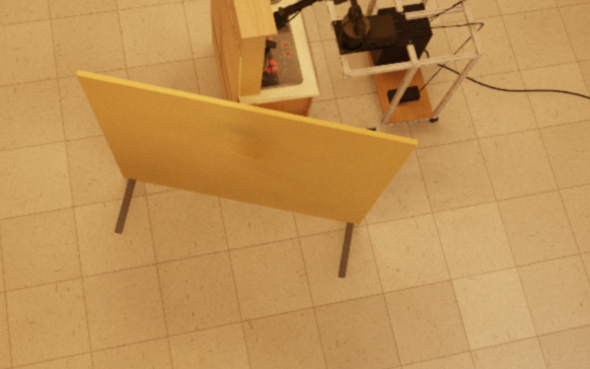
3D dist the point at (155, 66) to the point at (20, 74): 0.59 metres
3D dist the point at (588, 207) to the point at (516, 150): 0.41 metres
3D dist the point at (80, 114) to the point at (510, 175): 1.95 metres
